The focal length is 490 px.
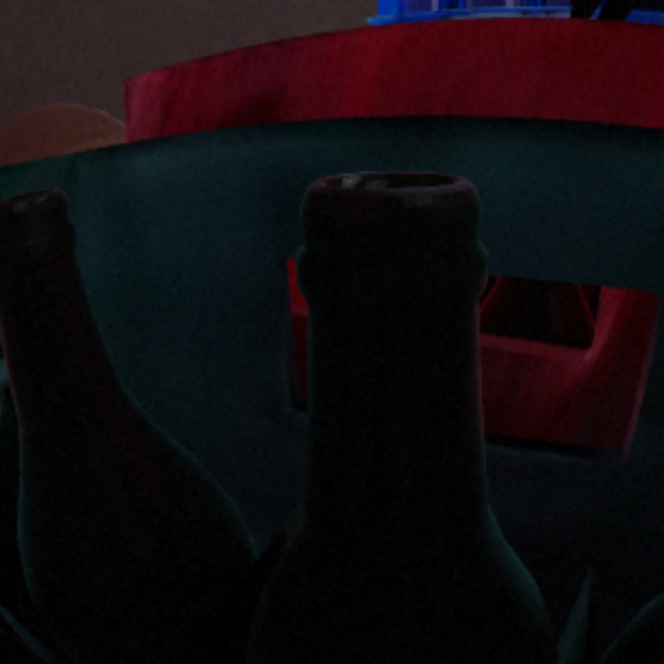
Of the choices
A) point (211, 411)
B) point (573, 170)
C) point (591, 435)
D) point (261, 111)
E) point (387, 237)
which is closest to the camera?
point (387, 237)

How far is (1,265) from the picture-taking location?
10.3cm

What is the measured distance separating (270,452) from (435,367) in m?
0.12

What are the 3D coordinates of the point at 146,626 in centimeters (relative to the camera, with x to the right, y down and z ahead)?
(-5.8, 8.7, 12.2)

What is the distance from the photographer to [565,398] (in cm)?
20.2

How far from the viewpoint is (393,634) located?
77 mm

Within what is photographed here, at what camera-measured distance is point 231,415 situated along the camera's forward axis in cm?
16.9

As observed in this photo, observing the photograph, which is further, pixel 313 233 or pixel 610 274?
pixel 610 274

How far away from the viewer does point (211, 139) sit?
0.13 meters

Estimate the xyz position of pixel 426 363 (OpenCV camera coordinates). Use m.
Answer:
(0.013, 0.004, 0.064)

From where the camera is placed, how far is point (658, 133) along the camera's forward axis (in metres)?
0.08

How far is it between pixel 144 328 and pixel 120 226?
0.04 m

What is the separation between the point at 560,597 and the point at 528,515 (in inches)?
1.72

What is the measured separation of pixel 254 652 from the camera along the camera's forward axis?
0.333 ft

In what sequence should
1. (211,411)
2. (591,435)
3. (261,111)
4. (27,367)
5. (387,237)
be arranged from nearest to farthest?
(387,237) → (27,367) → (211,411) → (591,435) → (261,111)

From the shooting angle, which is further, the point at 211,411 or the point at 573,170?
the point at 211,411

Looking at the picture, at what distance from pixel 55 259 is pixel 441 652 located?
0.12 metres

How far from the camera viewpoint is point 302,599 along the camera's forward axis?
3.47 inches

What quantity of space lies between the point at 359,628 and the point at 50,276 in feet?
0.35

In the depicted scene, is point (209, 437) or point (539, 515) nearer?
point (539, 515)

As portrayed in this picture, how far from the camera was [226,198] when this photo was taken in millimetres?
134

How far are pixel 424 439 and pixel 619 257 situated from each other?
0.07 metres

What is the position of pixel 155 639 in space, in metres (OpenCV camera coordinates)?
(-0.056, 0.092, 0.123)
